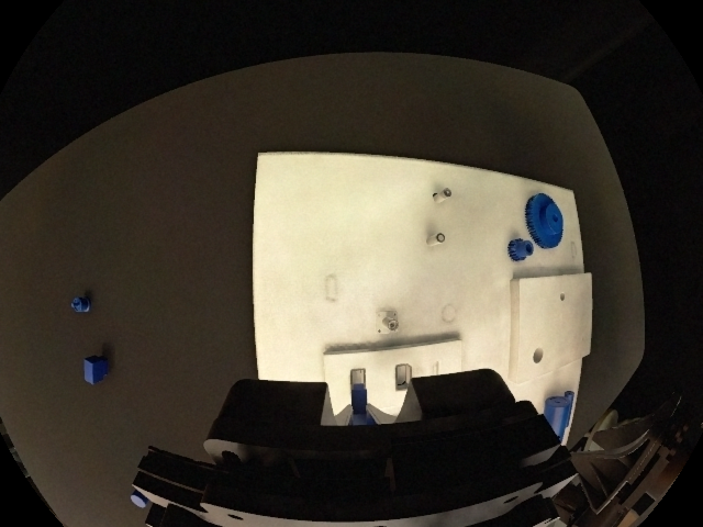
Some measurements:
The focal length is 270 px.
[INFO] line length point <344, 216> to the large blue gear at <543, 222> (mm): 210
[INFO] distance camera to the large blue gear at <543, 222> (mm): 232
[INFO] distance from camera to point <326, 56> (mm): 229
[INFO] distance between point <207, 245> and point <326, 152> (mm): 127
[INFO] viewer distance to point <344, 216> (mm): 208
